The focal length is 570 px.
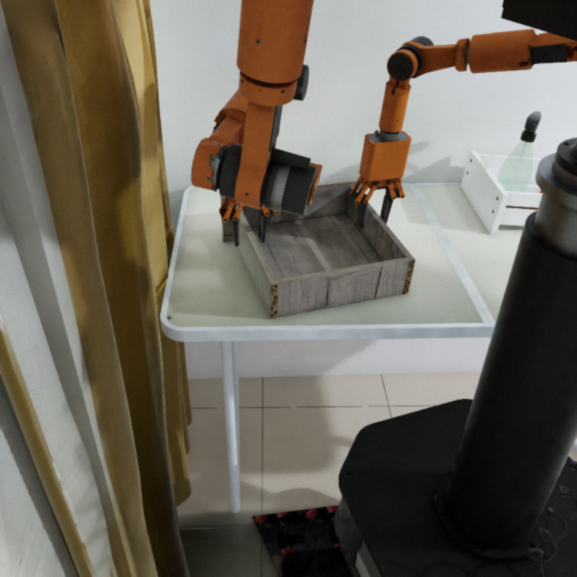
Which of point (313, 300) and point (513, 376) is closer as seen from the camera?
point (513, 376)

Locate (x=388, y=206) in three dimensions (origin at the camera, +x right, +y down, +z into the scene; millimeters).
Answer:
(205, -168, 1182)

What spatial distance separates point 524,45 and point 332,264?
0.511 m

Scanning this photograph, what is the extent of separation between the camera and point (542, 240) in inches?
27.46

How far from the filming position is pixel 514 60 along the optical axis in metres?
0.895

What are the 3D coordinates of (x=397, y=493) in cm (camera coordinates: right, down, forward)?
(20.4, 38.6, 107.5)

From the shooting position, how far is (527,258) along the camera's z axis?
28.09 inches

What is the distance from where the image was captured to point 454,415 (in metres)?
1.236

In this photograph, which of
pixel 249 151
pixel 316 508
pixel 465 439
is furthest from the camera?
pixel 316 508

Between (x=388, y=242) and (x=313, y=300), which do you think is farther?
(x=388, y=242)

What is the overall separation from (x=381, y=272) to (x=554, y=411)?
0.395 meters

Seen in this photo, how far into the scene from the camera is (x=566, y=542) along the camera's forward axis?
1.001m

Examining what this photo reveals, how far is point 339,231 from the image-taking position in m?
1.260

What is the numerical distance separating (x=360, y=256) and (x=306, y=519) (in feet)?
2.395

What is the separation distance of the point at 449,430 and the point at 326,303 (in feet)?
1.321

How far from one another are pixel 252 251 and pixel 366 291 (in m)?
0.229

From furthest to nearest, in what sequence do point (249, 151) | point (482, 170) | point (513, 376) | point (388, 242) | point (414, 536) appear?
point (482, 170) → point (388, 242) → point (414, 536) → point (513, 376) → point (249, 151)

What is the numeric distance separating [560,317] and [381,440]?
22.41 inches

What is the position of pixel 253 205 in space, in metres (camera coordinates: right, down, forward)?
(-0.041, -0.096, 0.666)

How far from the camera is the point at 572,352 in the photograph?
720 millimetres

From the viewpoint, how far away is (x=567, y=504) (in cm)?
106.4

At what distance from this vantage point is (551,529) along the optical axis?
3.353ft

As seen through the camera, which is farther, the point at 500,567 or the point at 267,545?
the point at 267,545
